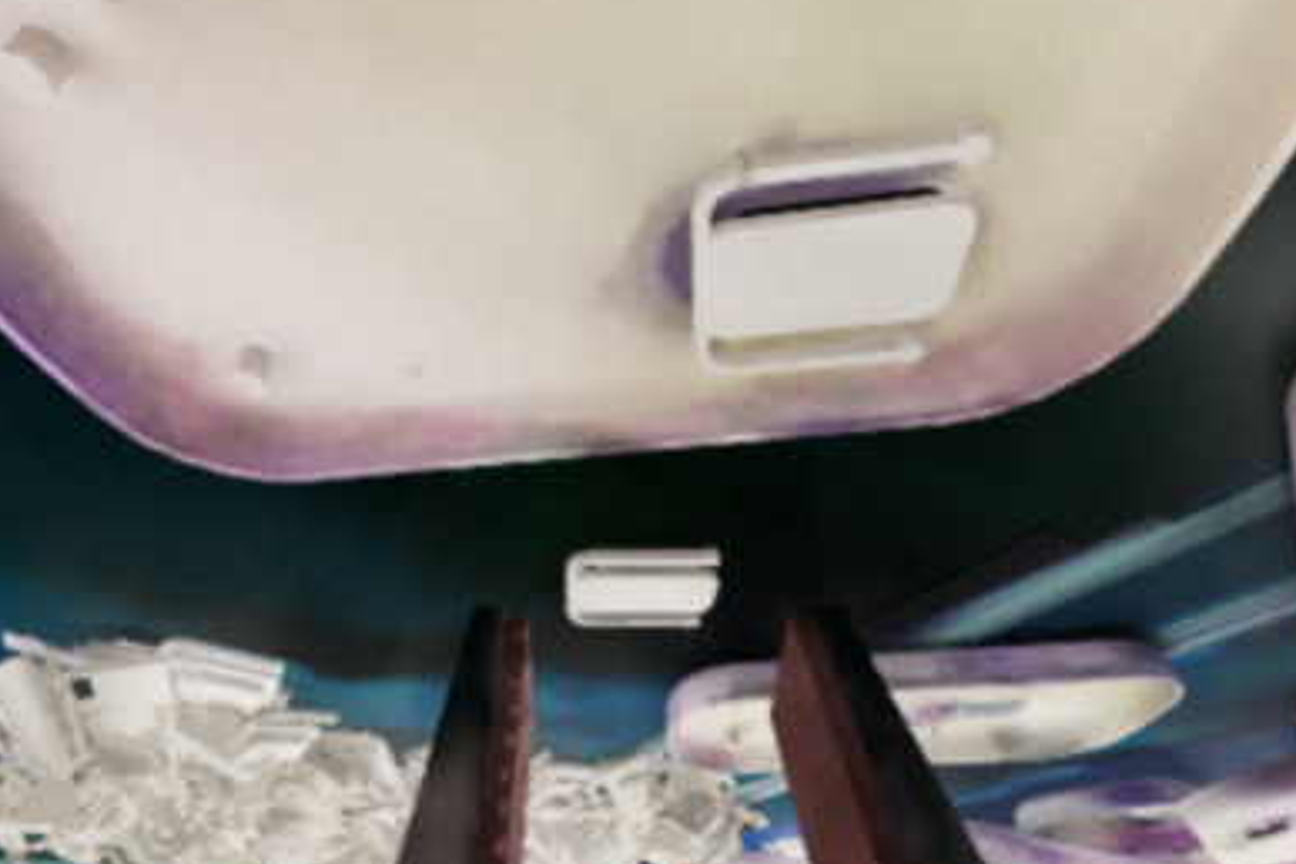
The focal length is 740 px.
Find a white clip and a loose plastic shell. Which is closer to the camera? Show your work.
White clip: pixel (651, 594), depth ≈ 10.1 cm
Loose plastic shell: pixel (1103, 704), depth ≈ 14.5 cm
Compare the depths: 10.1 < 14.5
Closer to the camera: white clip
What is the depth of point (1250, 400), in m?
0.08
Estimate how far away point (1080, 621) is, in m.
0.12
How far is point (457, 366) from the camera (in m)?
0.07
